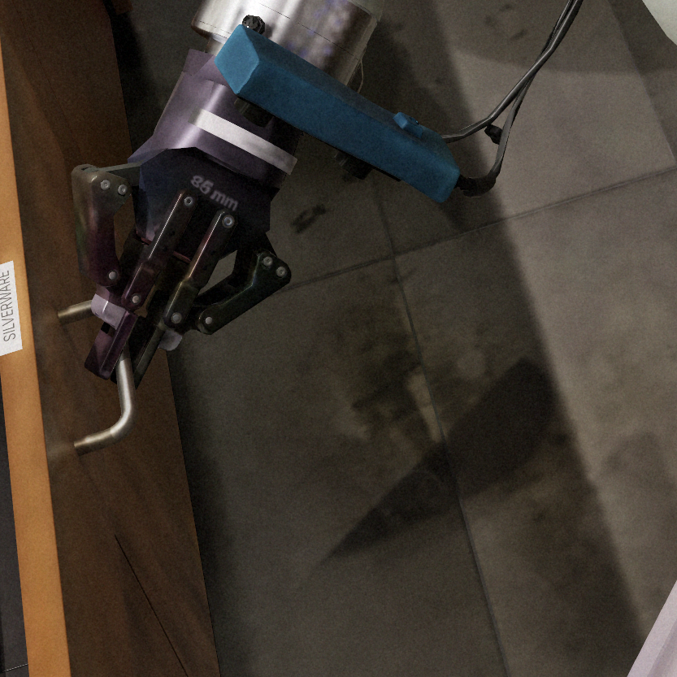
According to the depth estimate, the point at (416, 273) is 2.44 m from the camera.
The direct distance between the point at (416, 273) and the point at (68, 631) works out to 1.38 m.
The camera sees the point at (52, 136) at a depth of 1.47 m.
